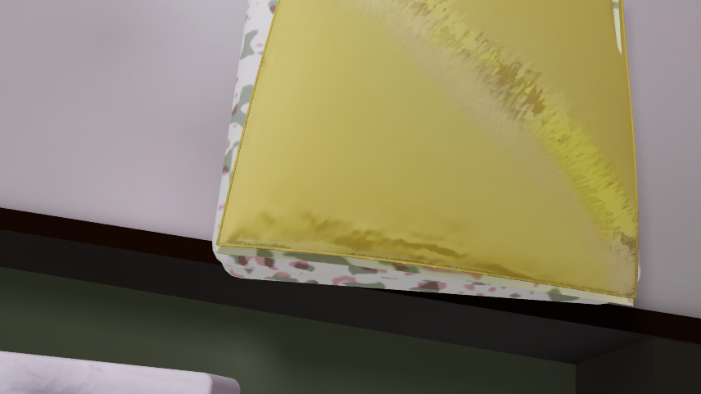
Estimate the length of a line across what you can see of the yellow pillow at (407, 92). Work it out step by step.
Actual size ≈ 57.8 cm
Edges: (257, 73), (633, 121)
Size in the image = √((633 − 257)² + (121 − 73)²) = 379 px
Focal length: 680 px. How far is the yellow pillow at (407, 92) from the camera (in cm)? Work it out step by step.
Distance = focal length × actual size / size in the image = 680 × 57.8 / 379 = 103.7 cm
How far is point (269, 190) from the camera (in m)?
0.999
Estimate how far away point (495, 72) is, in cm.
100.6
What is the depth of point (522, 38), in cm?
104.8
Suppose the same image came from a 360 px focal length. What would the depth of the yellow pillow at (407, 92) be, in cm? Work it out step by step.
Distance = focal length × actual size / size in the image = 360 × 57.8 / 379 = 54.9 cm
